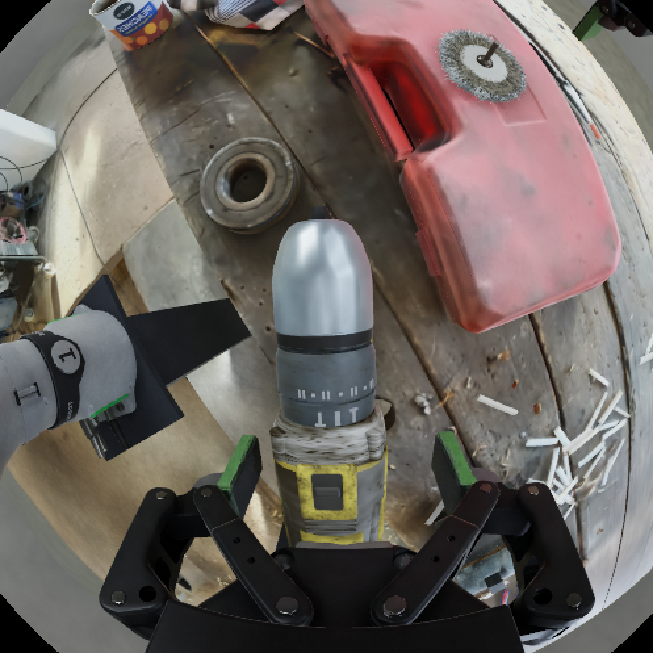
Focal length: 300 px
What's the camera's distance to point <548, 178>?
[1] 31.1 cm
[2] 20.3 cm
[2]
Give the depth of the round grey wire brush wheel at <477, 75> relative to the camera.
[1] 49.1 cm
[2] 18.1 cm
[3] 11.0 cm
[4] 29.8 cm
[2]
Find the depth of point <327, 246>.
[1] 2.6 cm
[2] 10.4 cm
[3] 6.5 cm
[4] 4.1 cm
[2]
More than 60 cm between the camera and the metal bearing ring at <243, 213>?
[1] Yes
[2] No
[2]
